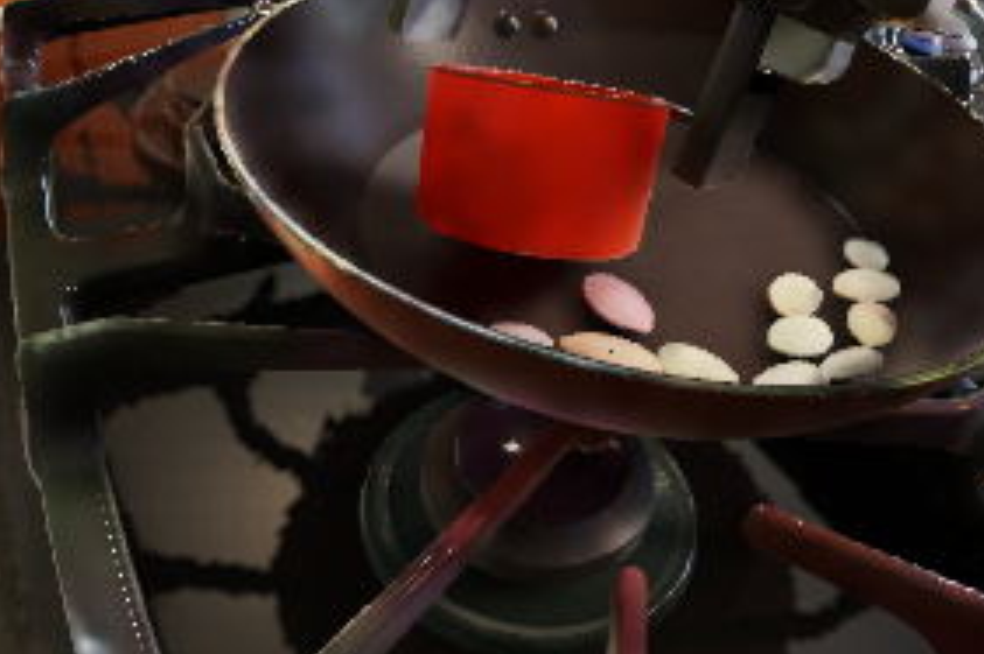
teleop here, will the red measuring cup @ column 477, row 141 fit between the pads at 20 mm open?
Nope.

